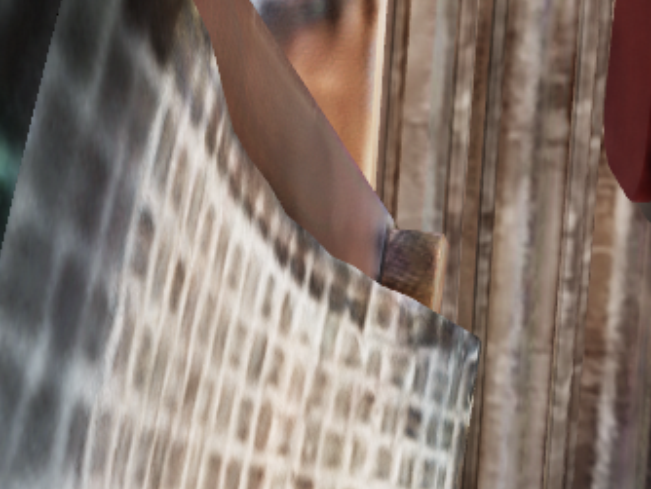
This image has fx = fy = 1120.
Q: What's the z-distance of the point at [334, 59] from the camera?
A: 613 millimetres
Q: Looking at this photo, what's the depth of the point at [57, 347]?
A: 207 millimetres
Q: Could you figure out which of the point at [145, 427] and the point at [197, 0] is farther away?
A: The point at [197, 0]
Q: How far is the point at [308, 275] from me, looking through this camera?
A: 447 millimetres
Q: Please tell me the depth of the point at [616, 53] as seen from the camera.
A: 159 millimetres
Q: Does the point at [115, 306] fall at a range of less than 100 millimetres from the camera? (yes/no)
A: No
